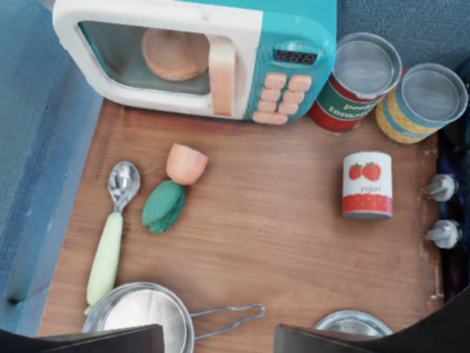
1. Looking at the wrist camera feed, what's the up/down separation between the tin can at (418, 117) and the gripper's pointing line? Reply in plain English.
31 millimeters up in the wrist view.
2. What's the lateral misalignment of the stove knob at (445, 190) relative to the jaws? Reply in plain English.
About 222 millimeters right, I think.
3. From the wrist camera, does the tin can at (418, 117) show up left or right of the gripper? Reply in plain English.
My answer: right.
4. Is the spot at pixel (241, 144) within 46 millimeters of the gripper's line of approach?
yes
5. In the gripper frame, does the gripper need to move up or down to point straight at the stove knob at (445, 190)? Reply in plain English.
Move the gripper down.
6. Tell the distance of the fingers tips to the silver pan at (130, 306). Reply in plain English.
239 millimeters, roughly.
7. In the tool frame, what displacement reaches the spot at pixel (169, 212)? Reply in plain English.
Using the gripper's own axes, the move from the fingertips to the spot at pixel (169, 212) is 54 millimeters left, 58 millimeters down and 209 millimeters forward.
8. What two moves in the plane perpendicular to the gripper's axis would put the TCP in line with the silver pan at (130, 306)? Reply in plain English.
Shift 91 millimeters left and 140 millimeters down.
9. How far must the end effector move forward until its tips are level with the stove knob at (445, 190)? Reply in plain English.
222 millimeters.
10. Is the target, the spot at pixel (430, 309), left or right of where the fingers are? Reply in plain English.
Going by the photo, right.
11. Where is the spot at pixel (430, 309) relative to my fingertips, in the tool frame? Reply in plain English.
Go 206 millimeters right, 149 millimeters down and 177 millimeters forward.
